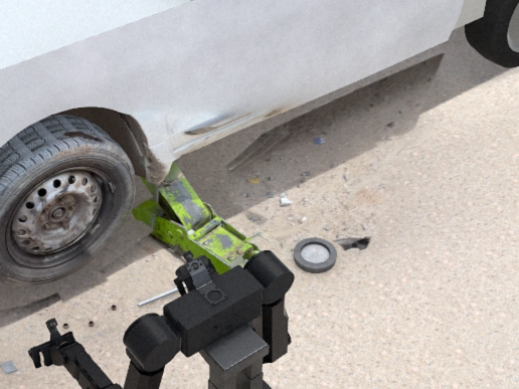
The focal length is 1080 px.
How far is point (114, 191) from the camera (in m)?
4.059
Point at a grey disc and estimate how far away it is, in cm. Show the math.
Pixel: (317, 250)
Edge pixels: (293, 255), (336, 255)
Span in pixels = 336 - 293 = 43 px
Physical span: about 17.8 cm
Depth = focal length * physical span / span in pixels = 1080 * 17.8 / 43 = 447.1 cm
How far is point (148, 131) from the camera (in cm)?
397.4
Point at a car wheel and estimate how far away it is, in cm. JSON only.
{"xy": [57, 155], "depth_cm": 375.9}
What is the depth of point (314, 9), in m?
4.234
